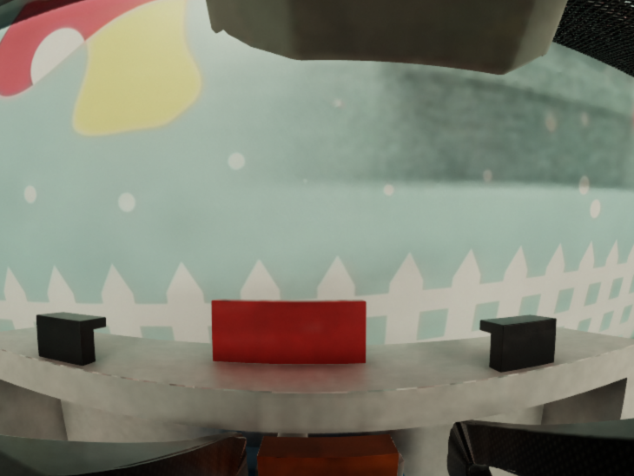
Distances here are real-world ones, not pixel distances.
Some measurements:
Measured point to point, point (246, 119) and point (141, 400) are 201 mm apart.
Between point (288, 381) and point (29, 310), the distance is 307 mm.
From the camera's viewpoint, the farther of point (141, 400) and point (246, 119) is point (246, 119).
